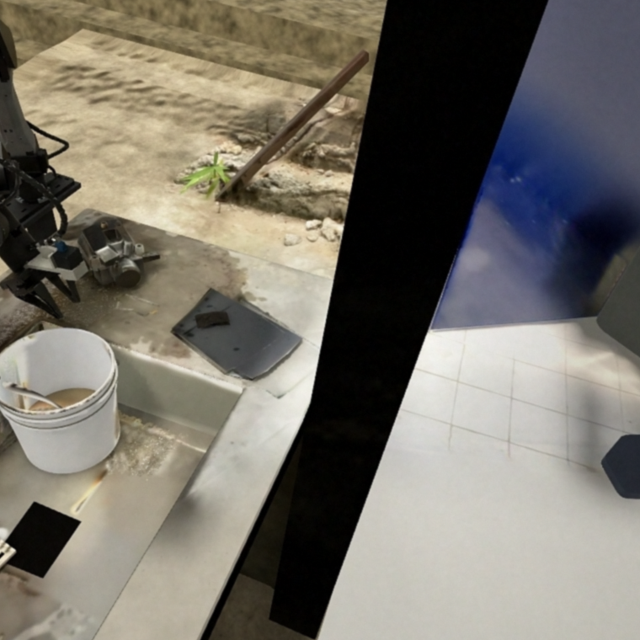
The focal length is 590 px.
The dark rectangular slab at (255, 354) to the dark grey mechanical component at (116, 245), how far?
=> approximately 35.4 cm
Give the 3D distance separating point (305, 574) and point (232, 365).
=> approximately 58.3 cm
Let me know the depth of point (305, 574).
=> approximately 131.5 cm
